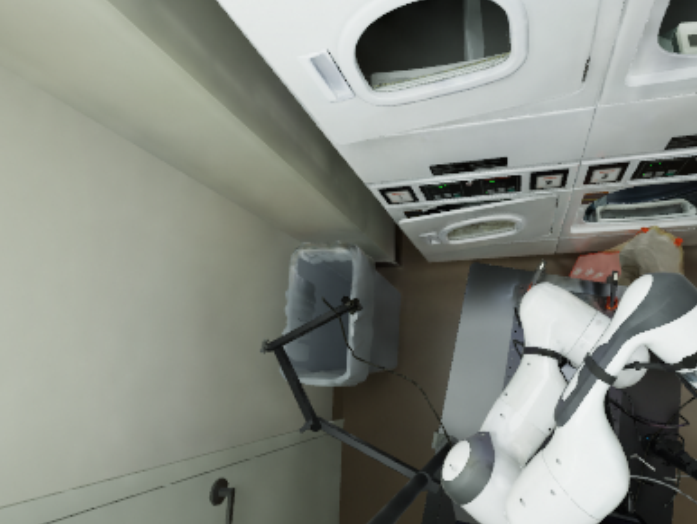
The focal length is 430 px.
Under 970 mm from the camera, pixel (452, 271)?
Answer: no
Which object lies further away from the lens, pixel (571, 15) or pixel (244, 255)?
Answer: pixel (244, 255)
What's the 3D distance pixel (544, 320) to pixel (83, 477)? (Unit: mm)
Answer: 1084
